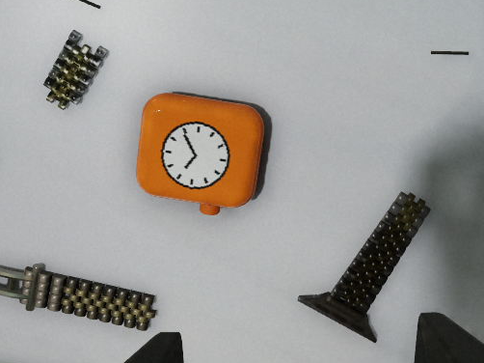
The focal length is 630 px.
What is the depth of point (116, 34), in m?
0.210
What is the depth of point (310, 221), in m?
0.223
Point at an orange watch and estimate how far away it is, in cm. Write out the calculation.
Position in the image: (174, 146)
Opposite edges: (138, 145), (259, 164)
Size in pixels = sqrt((259 - 138)**2 + (164 - 145)**2) = 122 px
Physical size ~ 4.0 cm
Depth = focal length * physical size / size in pixels = 630 * 4.0 / 122 = 20.7 cm
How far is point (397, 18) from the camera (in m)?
0.208
